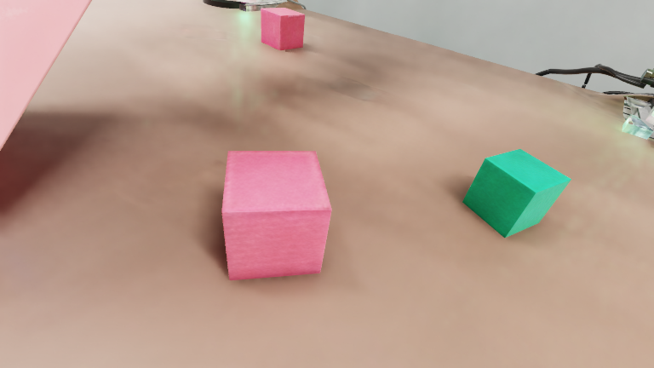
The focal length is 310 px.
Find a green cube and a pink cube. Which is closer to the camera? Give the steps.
Green cube: pixel (509, 191), depth ≈ 25.1 cm
Pink cube: pixel (274, 196), depth ≈ 17.9 cm
Compare the depths: 17.9 < 25.1
Answer: pink cube
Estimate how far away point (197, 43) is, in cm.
57.4
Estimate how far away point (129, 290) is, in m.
0.19
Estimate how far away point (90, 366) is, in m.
0.15
